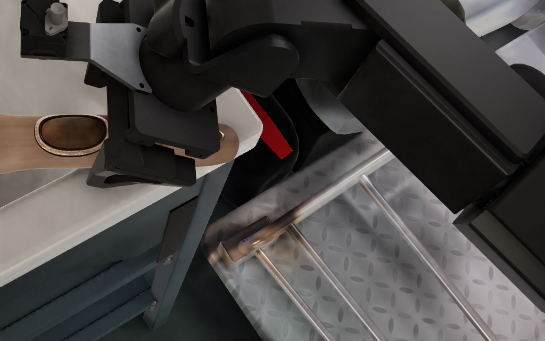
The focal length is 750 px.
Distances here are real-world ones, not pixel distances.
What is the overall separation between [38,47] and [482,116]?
24.6 cm

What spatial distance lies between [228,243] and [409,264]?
314 millimetres

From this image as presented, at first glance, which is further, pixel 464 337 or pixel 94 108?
pixel 464 337

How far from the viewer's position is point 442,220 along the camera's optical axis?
4.267 feet

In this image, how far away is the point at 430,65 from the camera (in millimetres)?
400

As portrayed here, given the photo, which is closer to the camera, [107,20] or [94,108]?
[107,20]

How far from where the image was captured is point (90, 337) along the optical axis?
1094 millimetres

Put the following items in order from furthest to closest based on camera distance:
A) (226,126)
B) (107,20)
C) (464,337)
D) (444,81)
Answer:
1. (464,337)
2. (226,126)
3. (107,20)
4. (444,81)

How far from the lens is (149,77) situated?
1.508ft

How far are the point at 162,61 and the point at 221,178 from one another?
0.902ft

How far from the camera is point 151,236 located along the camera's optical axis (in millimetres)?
758

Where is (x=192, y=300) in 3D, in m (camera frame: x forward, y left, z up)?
(1.355, 0.144, -0.234)

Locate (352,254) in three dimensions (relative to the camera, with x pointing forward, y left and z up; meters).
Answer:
(1.240, -0.132, -0.139)

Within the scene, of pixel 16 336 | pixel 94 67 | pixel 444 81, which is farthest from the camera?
pixel 16 336

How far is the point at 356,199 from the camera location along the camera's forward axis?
4.205 feet

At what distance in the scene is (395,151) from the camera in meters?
0.450

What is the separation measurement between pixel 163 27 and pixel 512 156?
0.208 meters

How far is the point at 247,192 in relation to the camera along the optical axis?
1326 mm

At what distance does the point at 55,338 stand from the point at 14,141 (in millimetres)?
628

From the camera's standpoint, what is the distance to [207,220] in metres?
0.830

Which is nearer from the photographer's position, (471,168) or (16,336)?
(471,168)

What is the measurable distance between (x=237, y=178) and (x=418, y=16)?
2.963 ft

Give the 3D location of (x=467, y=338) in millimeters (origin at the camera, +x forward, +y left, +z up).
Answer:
(1226, -317, -273)
